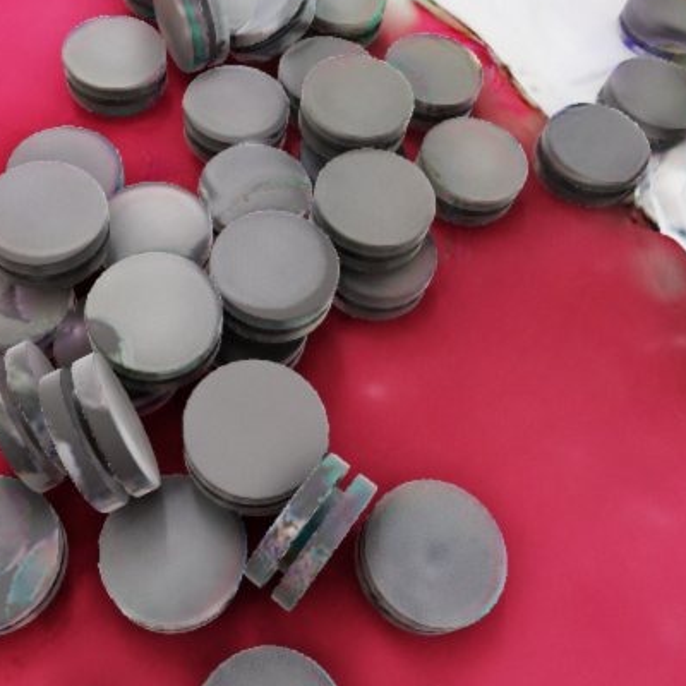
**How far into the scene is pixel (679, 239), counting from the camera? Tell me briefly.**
Maybe 0.227 metres.

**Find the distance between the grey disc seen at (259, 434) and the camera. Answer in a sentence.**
It's about 0.168 metres away.

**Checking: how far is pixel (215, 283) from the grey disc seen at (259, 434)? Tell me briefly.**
Around 0.040 metres, point to point.

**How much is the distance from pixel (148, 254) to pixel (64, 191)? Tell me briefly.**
0.030 metres

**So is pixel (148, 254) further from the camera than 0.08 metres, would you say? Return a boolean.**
True

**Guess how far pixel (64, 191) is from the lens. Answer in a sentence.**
Pixel (64, 191) sits about 0.188 metres away.

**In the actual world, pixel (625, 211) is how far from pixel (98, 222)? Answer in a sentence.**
I get 0.163 metres.

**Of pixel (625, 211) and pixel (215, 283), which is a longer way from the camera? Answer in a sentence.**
Pixel (625, 211) is more distant.

